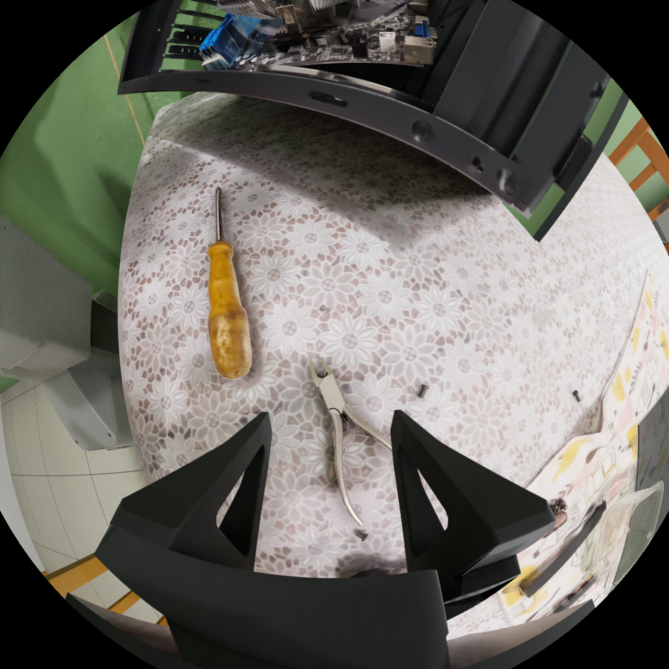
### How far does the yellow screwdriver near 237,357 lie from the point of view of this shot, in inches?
5.2 in

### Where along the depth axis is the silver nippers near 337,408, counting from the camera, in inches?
5.7 in

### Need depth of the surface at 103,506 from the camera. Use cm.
69.9 cm

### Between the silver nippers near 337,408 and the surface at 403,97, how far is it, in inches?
6.7 in

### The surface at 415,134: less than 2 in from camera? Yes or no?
no

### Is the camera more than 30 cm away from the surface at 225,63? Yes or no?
no

